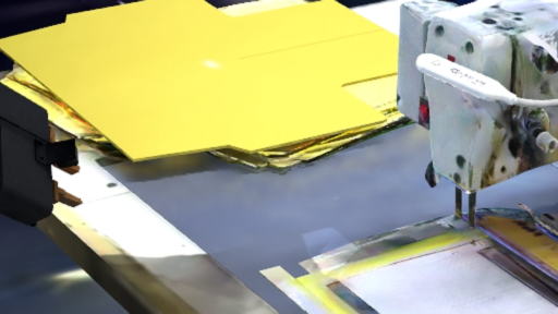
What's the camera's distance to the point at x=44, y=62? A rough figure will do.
2.6 metres
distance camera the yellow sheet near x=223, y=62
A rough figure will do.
2.6 metres
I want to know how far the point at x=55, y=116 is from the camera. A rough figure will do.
2.5 metres
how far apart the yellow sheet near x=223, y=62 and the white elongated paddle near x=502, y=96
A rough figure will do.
0.7 metres
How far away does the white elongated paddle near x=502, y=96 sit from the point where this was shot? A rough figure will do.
2.0 metres
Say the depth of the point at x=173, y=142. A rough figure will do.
2.4 metres
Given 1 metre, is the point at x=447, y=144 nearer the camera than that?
no
